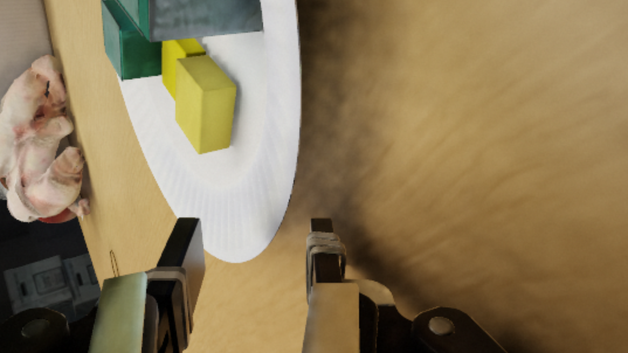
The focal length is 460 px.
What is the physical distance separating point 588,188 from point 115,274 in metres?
0.664

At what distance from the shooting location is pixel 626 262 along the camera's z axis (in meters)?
0.084

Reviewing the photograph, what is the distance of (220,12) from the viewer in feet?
0.472

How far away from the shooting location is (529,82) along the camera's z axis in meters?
0.089

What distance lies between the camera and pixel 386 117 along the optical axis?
0.123 metres

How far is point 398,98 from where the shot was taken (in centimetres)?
11.7

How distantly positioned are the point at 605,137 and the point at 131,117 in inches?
10.26

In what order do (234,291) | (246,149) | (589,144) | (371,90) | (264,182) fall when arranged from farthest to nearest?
(234,291) → (246,149) → (264,182) → (371,90) → (589,144)

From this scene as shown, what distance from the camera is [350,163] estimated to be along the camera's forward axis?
0.460ft

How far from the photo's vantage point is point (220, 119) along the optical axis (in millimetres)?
189

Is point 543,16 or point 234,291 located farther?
point 234,291

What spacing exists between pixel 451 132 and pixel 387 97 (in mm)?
21

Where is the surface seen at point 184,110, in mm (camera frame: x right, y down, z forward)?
(-56, -29, 196)

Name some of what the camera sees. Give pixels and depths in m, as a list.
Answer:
- yellow block (209, 115): 0.184 m

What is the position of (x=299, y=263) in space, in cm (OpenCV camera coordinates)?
(-0.6, 3.5, 18.3)

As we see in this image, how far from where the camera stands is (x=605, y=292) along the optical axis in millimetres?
88

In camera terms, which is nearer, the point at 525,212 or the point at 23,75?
the point at 525,212
